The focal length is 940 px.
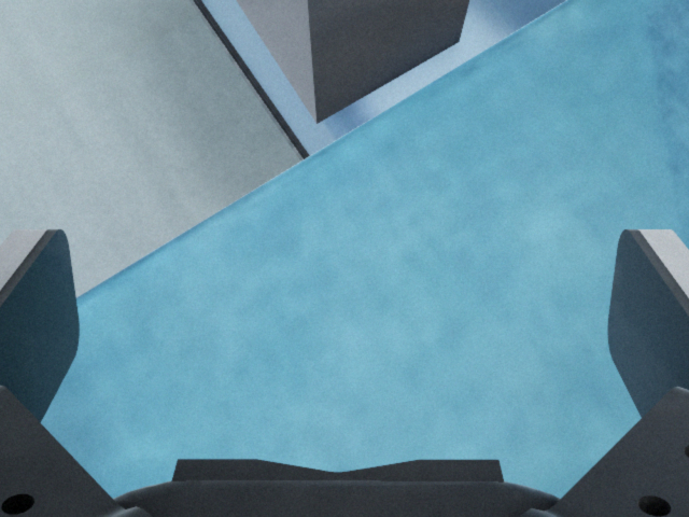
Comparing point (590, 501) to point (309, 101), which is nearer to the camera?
point (590, 501)

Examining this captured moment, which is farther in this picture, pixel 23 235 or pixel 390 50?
pixel 390 50

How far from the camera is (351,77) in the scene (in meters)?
0.722

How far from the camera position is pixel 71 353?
0.147 m

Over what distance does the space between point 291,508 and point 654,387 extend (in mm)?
66

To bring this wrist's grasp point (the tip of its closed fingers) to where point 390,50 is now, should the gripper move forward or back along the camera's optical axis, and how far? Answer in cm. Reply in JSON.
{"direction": "forward", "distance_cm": 56.4}

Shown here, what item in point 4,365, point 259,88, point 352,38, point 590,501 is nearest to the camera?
point 590,501

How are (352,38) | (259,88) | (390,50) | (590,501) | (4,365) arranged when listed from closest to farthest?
(590,501) → (4,365) → (352,38) → (390,50) → (259,88)

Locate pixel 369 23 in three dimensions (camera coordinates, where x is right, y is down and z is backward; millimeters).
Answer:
(18, -164, -654)

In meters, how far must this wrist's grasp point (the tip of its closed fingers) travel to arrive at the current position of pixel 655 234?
0.049

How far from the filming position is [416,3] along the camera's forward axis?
66.9 centimetres

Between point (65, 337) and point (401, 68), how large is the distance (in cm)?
64.9

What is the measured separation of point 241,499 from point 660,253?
76 mm

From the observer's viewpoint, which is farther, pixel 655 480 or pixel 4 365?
pixel 4 365

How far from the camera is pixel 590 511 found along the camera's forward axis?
7.3cm

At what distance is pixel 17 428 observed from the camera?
8.3 cm

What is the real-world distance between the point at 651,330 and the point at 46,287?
0.086 meters

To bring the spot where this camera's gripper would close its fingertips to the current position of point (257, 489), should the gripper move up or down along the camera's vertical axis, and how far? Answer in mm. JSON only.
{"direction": "down", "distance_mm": 19}

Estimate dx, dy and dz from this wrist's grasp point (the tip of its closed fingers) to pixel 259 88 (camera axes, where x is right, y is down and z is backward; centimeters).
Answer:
(-8.9, -18.1, -83.9)

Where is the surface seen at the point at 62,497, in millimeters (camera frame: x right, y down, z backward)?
(-22, 19, -74)

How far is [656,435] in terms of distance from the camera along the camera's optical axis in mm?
82

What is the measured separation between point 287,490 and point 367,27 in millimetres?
603

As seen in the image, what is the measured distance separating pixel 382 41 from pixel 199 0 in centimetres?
39.1

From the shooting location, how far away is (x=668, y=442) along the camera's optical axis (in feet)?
0.266

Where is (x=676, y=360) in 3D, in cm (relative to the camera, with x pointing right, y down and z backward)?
(4.2, 1.3, -11.9)

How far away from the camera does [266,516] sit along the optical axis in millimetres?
81

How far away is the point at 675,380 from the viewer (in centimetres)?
11.9
